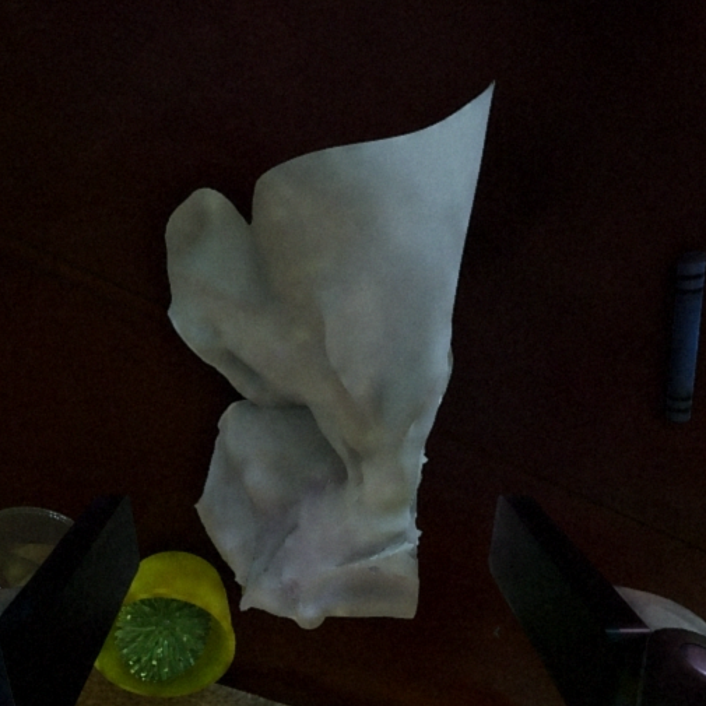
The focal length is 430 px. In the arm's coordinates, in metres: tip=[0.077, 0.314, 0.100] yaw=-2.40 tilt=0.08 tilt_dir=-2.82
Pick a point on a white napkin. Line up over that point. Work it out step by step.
White napkin: at (305, 487)
Going straight down, the gripper lands at: (300, 430)
Error right in the image ~ 0.002 m
Error up in the image ~ -0.023 m
Image right, in the arm's axes = (cos(yaw), sin(yaw)) = (cos(-2.40), sin(-2.40)) = (-0.737, -0.675)
Image up, in the arm's axes = (-sin(yaw), cos(yaw)) = (0.675, -0.737)
Move = error right * image right + error up * image up = 0.002 * (-0.737, -0.675) + (-0.023) * (0.675, -0.737) = (-0.017, 0.016) m
Goal = tip + move = (0.077, 0.314) + (-0.017, 0.016) = (0.060, 0.330) m
Length of the move = sqrt((-0.017)**2 + 0.016**2) = 0.023 m
Lined up to begin with (within 0.02 m)? 0.023 >= 0.02, so no
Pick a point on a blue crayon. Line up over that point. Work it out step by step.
Blue crayon: at (694, 287)
Going straight down, the gripper lands at: (300, 430)
Error right in the image ~ 0.154 m
Error up in the image ~ 0.045 m
Image right, in the arm's axes = (cos(yaw), sin(yaw)) = (cos(-2.40), sin(-2.40)) = (-0.737, -0.675)
Image up, in the arm's axes = (-sin(yaw), cos(yaw)) = (0.675, -0.737)
Move = error right * image right + error up * image up = 0.154 * (-0.737, -0.675) + 0.045 * (0.675, -0.737) = (-0.083, -0.137) m
Goal = tip + move = (0.077, 0.314) + (-0.083, -0.137) = (-0.006, 0.177) m
Length of the move = sqrt((-0.083)**2 + (-0.137)**2) = 0.160 m
Lined up to begin with (within 0.02 m)? 0.160 >= 0.02, so no
